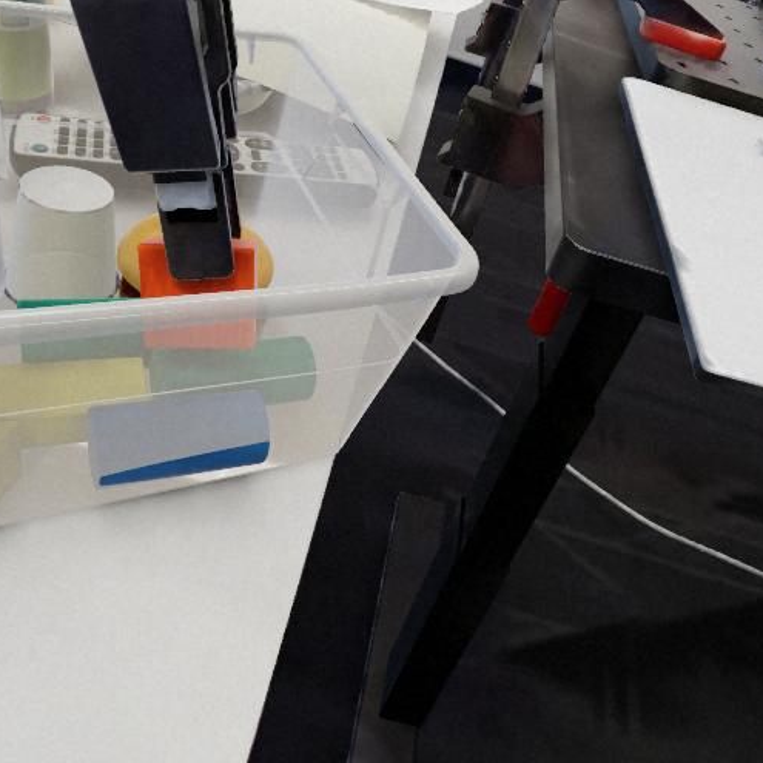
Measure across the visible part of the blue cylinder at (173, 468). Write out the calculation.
True size ~ 5.9 cm
Endpoints: (99, 483), (267, 451)
Size in pixels = sqrt((267 - 99)**2 + (483 - 451)**2) = 171 px
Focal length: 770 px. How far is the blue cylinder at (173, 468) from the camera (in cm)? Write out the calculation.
Distance from the camera = focal length * true size / size in pixels = 770 * 5.9 / 171 = 26.6 cm
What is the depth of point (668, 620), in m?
1.235
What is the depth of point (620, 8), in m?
0.456
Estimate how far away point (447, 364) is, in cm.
157.6
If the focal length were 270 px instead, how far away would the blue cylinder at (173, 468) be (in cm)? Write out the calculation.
Distance from the camera = focal length * true size / size in pixels = 270 * 5.9 / 171 = 9.3 cm
